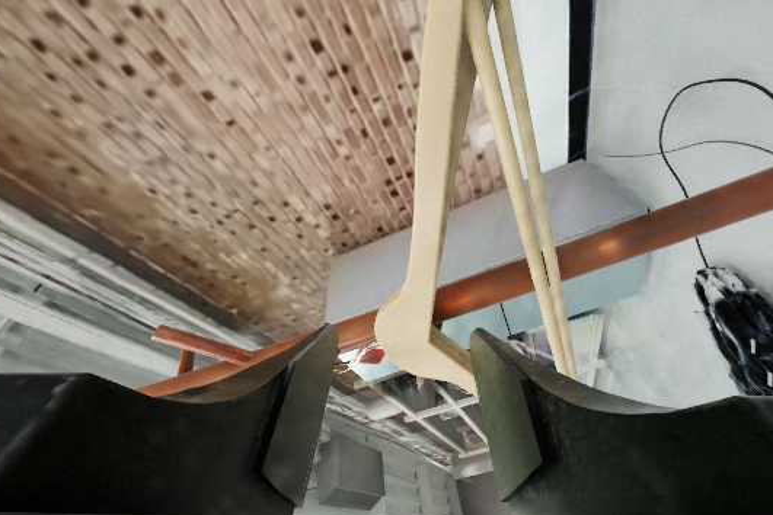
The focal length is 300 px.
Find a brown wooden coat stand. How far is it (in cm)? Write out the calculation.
Position in the image: (584, 249)
Endpoints: (707, 190), (721, 228)
Apparent size = √((721 − 707)² + (228 − 190)²) = 40 px
Actual size ≈ 3.2 cm
Depth = focal length × actual size ÷ apparent size = 300 × 3.2 ÷ 40 = 24.0 cm
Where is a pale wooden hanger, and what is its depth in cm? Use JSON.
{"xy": [406, 330], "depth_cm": 25.3}
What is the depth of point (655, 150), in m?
1.059
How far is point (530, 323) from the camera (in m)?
1.513
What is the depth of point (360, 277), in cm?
159.0
